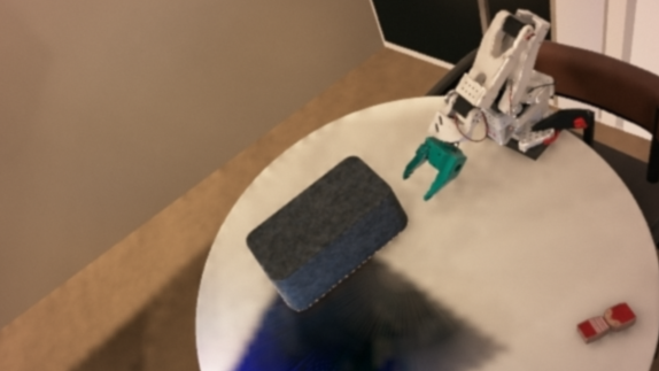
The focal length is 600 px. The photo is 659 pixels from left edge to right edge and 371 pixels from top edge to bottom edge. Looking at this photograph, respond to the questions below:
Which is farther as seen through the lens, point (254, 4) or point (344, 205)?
point (254, 4)

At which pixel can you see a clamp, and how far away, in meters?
[575, 117], 0.968 meters

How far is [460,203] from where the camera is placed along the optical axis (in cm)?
100.3

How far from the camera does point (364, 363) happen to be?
35.38 inches

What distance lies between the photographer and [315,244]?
930mm

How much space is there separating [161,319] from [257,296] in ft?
3.497

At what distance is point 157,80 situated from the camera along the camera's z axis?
6.311ft

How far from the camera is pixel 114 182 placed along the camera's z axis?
6.750 ft

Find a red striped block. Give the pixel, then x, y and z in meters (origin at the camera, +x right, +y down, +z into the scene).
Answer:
[592,327], at (0.352, 0.190, 0.808)

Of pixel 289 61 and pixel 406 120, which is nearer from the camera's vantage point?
pixel 406 120

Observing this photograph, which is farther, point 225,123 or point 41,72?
point 225,123

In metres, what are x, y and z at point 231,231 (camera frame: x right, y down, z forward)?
(-0.183, 0.086, 1.123)

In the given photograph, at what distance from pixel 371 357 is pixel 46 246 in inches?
61.13

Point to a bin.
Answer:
(319, 222)

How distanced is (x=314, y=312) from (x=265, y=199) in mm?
264

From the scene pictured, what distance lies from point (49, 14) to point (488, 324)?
1.409 metres

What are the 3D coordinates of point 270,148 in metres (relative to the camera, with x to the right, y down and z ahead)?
(-0.222, -0.138, 2.255)

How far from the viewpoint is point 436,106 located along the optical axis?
3.741 feet

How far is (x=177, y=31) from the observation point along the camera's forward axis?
1.861 meters

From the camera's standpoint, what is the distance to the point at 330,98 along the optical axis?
7.577 ft
